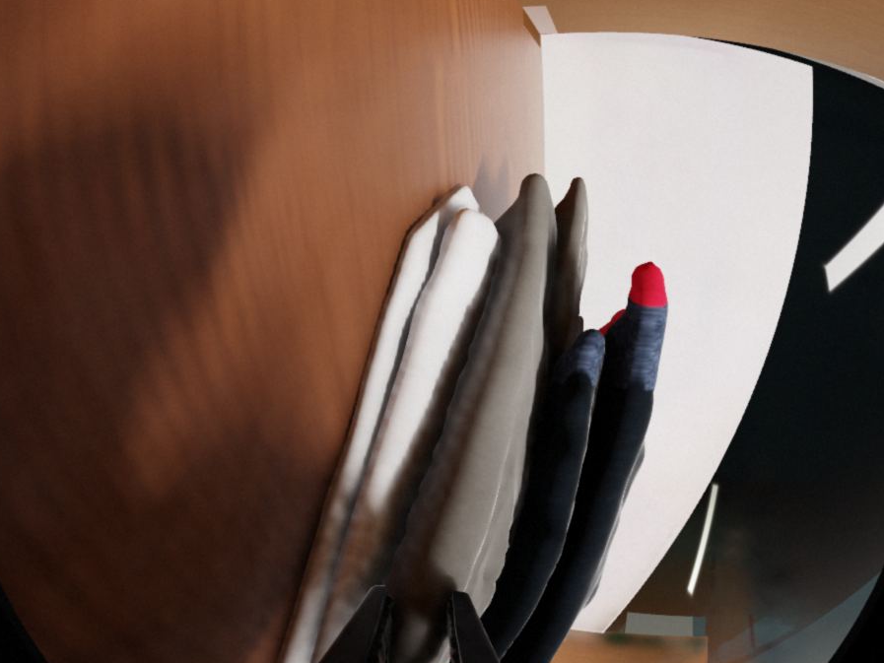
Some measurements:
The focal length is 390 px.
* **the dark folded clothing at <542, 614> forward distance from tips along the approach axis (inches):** 1.6
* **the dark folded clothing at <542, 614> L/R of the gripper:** right
